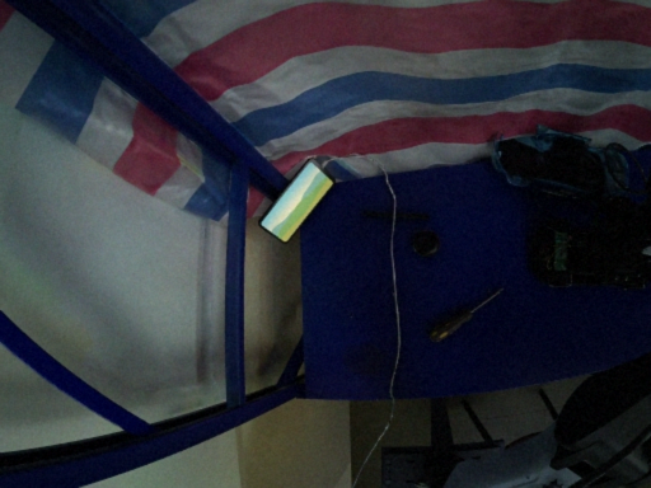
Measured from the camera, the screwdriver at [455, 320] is 0.488 m away.
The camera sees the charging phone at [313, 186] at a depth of 0.604 m.
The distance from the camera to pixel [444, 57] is 0.311 m.
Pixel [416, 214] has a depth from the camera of 0.561 m.
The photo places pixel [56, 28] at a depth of 0.190 m.
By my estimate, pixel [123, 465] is 0.197 m from the camera.
